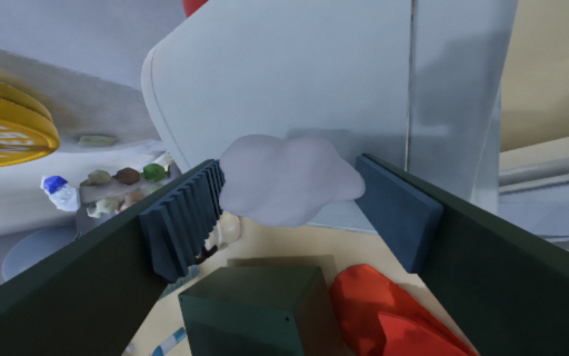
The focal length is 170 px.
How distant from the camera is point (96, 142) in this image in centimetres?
64.4

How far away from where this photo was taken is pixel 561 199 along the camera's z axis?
156 millimetres

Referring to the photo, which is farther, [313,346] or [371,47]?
[313,346]

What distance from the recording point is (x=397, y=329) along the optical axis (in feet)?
1.216

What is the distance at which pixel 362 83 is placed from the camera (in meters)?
0.081

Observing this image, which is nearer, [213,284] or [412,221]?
[412,221]

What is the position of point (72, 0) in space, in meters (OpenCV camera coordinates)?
(-0.331, -0.277, 0.267)

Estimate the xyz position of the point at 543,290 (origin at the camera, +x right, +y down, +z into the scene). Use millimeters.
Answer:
(37, 16, 25)

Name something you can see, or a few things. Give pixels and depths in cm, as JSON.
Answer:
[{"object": "gray dumbbell rack", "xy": [143, 188], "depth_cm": 74.3}, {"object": "flat irregular blob", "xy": [273, 169], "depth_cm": 6.8}, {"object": "yellow bumper plate", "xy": [27, 104], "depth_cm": 36.2}, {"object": "pale dumbbell", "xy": [96, 178], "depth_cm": 61.0}, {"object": "green dumbbell", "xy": [152, 172], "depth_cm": 74.7}, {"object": "blue white cylinder", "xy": [161, 348], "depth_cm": 101.3}]

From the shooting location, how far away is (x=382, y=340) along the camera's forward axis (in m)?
0.501

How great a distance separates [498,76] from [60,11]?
54.0cm

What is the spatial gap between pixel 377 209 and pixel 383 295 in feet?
1.931

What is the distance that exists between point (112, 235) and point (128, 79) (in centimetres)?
59.1

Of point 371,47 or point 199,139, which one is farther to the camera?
point 199,139

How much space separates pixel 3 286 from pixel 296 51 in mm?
113

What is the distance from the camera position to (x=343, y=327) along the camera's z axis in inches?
21.98

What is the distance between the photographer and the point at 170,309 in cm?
121.6

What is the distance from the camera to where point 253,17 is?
94 millimetres
